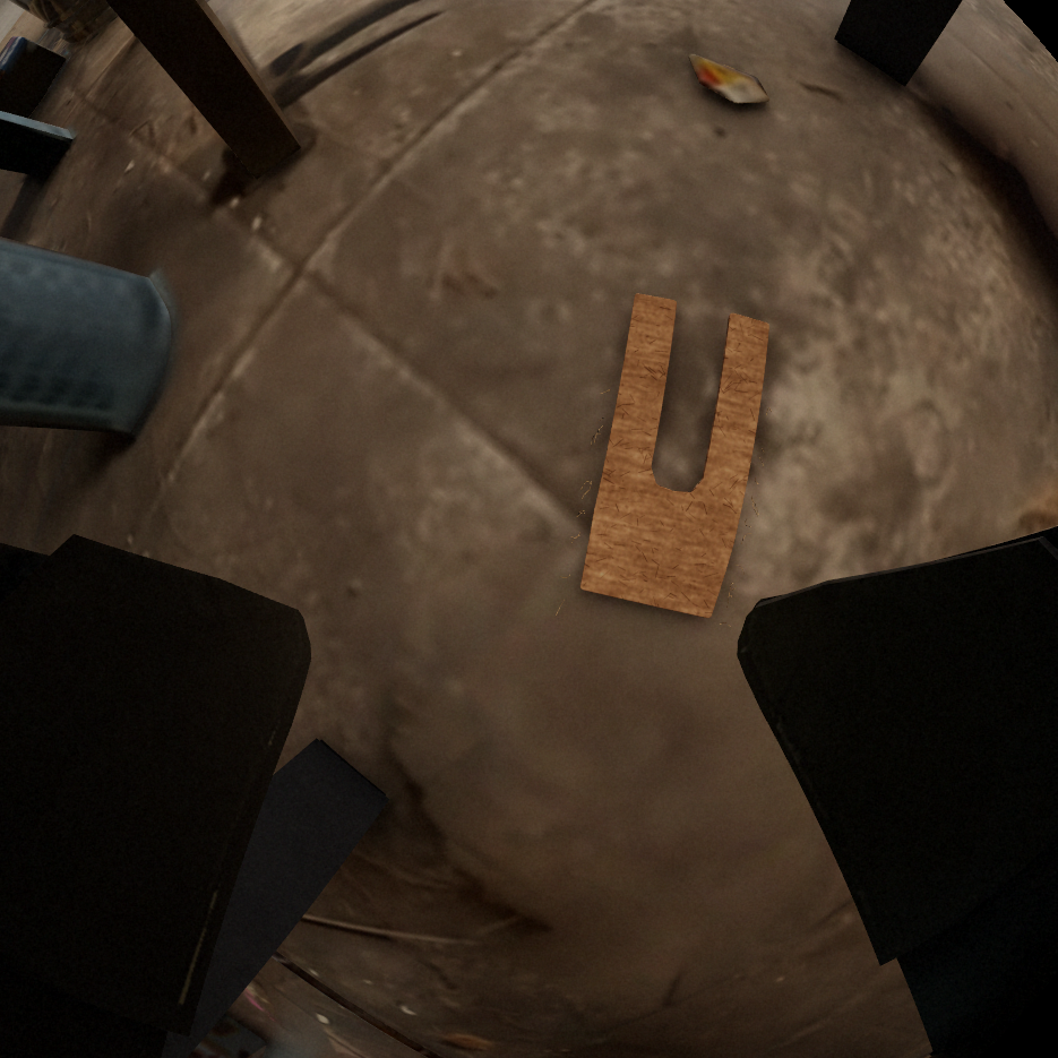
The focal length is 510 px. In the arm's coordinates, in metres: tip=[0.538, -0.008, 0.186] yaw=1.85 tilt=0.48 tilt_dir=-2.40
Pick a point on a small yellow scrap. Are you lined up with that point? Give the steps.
Small yellow scrap: pixel (731, 82)
Spot straight below the gripper: (566, 538)
Error right in the image ~ 0.079 m
Error up in the image ~ 0.192 m
Image right, in the arm's axes = (cos(yaw), sin(yaw)) = (cos(1.85), sin(1.85)) = (-0.276, 0.961)
Image up, in the arm's axes = (-sin(yaw), cos(yaw)) = (-0.961, -0.276)
Move = error right * image right + error up * image up = 0.079 * (-0.276, 0.961) + 0.192 * (-0.961, -0.276) = (-0.206, 0.023) m
Target = tip + move = (0.538, -0.008) + (-0.206, 0.023) = (0.332, 0.015) m
Length of the move = sqrt((-0.206)**2 + 0.023**2) = 0.207 m
Lined up (within 0.02 m)? 0.207 >= 0.02, so no
